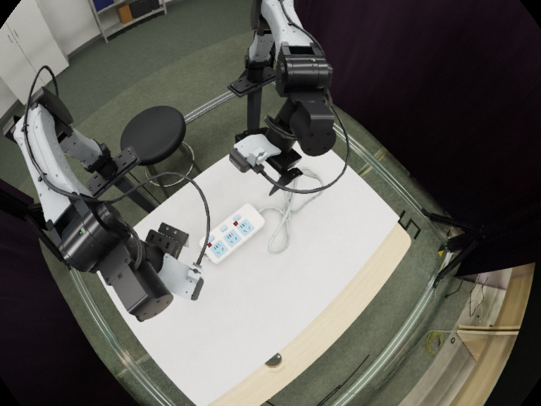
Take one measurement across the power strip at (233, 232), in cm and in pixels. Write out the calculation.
Real size ≈ 7.2 cm
Opposite edges: (224, 221), (242, 243)
Size in pixels = sqrt((242 - 224)^2 + (243 - 221)^2) = 28 px
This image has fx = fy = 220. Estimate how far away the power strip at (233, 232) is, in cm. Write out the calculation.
Distance from the camera = focal length * real size / size in pixels = 220 * 7.2 / 28 = 56.6 cm
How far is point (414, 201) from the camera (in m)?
1.356
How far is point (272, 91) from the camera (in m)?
1.628
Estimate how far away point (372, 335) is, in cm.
103.9
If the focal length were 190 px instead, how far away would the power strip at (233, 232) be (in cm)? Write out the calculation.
Distance from the camera = focal length * real size / size in pixels = 190 * 7.2 / 28 = 48.9 cm
